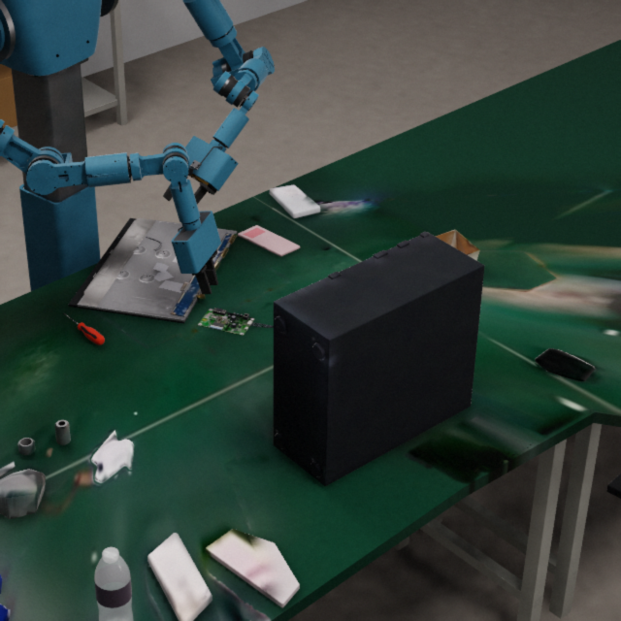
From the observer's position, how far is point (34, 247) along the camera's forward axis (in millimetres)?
3744

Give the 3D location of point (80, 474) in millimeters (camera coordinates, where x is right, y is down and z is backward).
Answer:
(-463, 330, -2937)

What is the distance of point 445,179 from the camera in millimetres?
3961

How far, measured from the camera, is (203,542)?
278.1 centimetres

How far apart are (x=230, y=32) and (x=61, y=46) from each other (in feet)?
1.75

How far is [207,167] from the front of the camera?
351.8cm

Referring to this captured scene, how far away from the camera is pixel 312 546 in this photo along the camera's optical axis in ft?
9.11

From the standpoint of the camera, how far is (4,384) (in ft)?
10.43

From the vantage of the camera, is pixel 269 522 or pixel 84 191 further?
pixel 84 191

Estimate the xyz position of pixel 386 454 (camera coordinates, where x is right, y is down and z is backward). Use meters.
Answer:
(0.157, 0.296, -3.004)

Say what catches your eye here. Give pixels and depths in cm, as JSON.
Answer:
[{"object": "pink rectangular block", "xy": [259, 232], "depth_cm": 370.1}, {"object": "water bottle", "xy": [107, 570], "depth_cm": 246.4}, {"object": "green circuit board", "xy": [212, 318], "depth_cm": 339.3}, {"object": "white rectangular block", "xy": [178, 588], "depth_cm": 265.0}, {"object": "black computer equipment", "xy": [377, 345], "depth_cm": 282.0}, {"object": "white angular block", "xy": [261, 556], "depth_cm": 273.5}]

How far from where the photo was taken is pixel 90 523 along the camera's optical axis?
2820mm

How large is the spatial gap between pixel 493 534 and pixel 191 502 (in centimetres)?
126.0

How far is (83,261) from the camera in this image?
12.355 feet

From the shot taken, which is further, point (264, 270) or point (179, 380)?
point (264, 270)

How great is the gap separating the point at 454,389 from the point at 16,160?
1.11m

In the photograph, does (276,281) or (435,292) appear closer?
(435,292)

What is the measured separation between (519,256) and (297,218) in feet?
1.90
